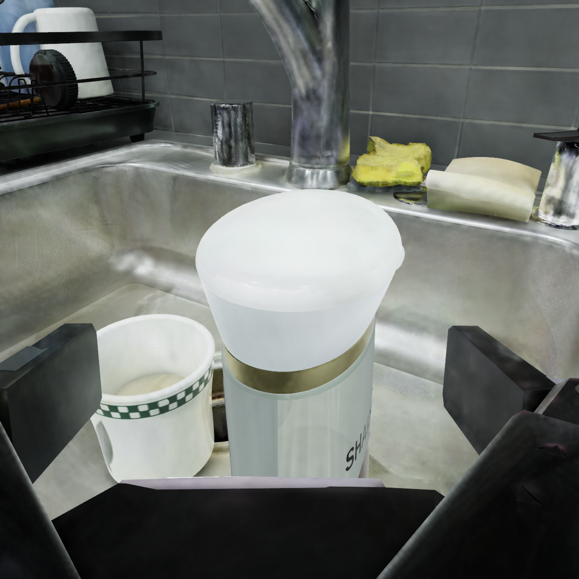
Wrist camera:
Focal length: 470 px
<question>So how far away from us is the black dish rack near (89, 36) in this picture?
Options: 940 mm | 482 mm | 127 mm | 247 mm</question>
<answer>482 mm</answer>
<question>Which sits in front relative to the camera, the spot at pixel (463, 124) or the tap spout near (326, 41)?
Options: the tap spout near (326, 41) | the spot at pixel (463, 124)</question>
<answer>the tap spout near (326, 41)</answer>
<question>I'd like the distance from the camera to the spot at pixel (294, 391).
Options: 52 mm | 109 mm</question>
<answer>109 mm</answer>
